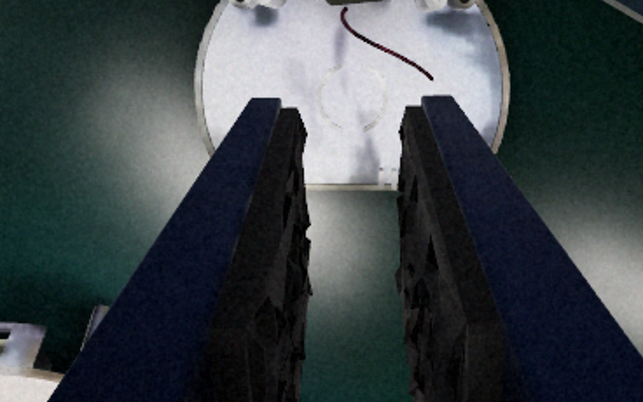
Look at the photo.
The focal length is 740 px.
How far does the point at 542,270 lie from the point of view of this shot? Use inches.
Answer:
Roughly 1.8 in.
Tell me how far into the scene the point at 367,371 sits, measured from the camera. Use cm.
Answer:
Roughly 22.3 cm.
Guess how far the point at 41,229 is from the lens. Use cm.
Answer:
Roughly 21.6 cm.
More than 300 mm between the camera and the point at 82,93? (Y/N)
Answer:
N.
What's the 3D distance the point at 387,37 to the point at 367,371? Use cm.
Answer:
Roughly 9.9 cm.
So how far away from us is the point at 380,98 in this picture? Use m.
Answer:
Roughly 0.201 m.
